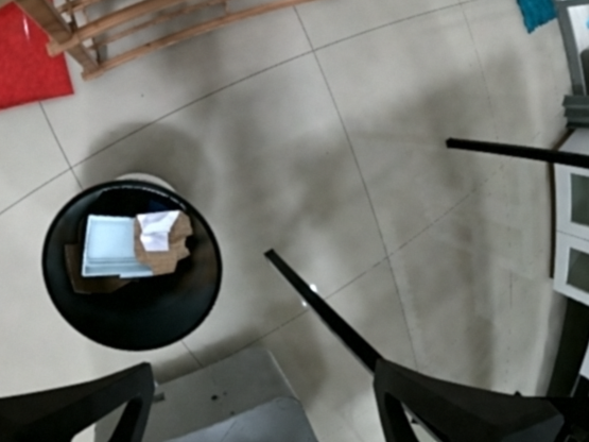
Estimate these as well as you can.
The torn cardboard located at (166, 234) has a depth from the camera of fifty-seven centimetres.
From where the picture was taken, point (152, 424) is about sixty-one centimetres away.
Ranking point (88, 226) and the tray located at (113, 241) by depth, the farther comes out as the tray located at (113, 241).
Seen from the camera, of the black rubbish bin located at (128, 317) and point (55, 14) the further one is the black rubbish bin located at (128, 317).
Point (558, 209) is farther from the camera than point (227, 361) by forty-nine centimetres.
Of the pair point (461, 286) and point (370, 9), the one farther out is point (461, 286).
